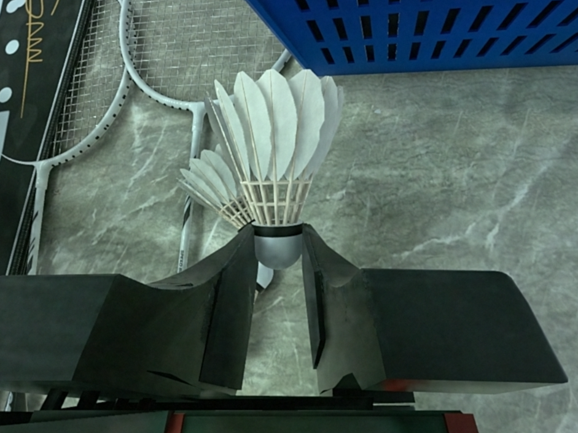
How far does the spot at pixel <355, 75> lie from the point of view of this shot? Approximately 26.4 cm.
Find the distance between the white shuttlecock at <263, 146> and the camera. Approximately 11.5 cm.
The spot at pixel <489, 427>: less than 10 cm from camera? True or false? False.
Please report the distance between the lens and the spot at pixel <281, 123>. Approximately 11.1 cm.
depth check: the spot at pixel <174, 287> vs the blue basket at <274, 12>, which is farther The blue basket at <274, 12>.
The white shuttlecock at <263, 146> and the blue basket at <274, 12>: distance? Approximately 12.3 cm.
